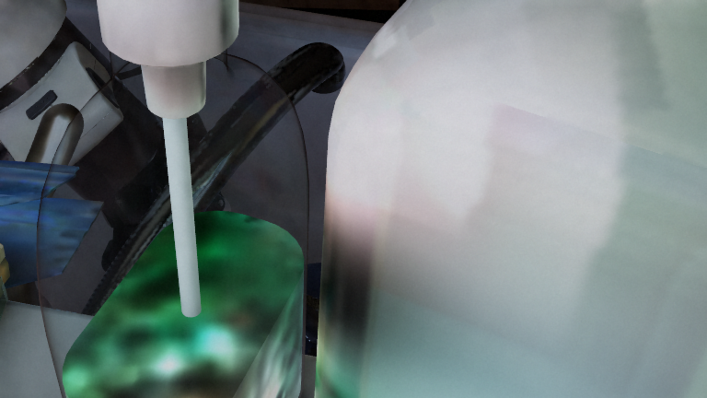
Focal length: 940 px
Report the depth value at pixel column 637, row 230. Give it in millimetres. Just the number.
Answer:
114
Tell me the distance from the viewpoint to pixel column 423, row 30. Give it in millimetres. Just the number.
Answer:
126
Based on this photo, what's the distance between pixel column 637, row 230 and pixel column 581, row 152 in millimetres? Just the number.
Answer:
12
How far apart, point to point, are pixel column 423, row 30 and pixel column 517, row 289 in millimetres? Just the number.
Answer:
37
